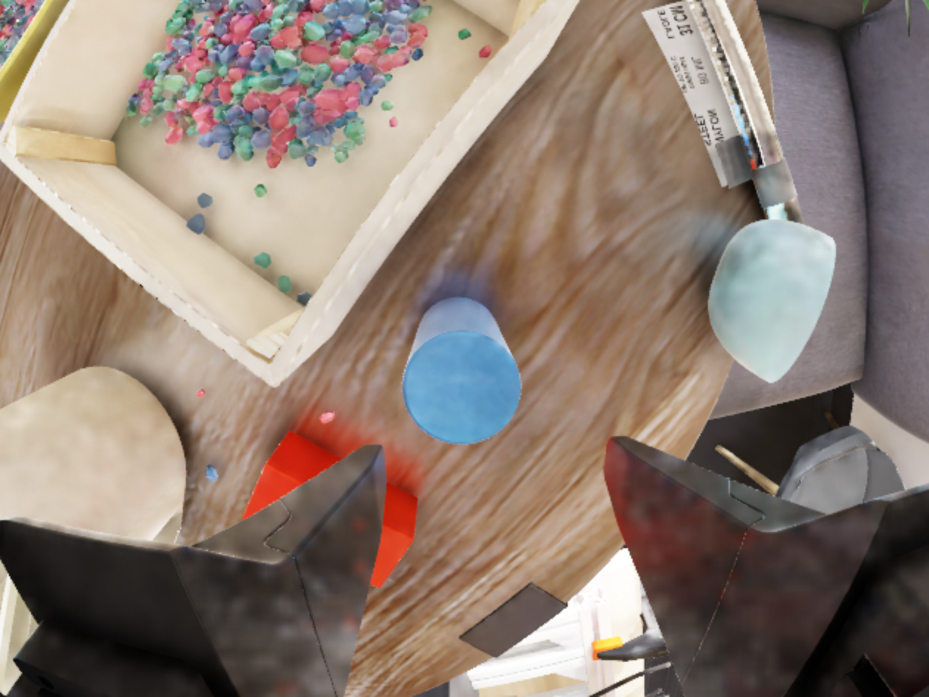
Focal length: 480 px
Aim at the blue block at 450,375 image vertical direction: Up.
side offset from the jaws to the ladle at 699,72: Right: 9 cm.
in-plane offset from the gripper axis to the point at 269,201: Left: 7 cm, up: 6 cm.
the light brown box at 232,112 alignment move from the gripper's centerline: Left: 9 cm, up: 10 cm.
range to the teal spoon at 771,265 from gripper tips: 10 cm.
fingertip plane to the light brown box at 232,112: 7 cm.
sideways offset of the blue block at 450,375 from fingertips: Left: 1 cm.
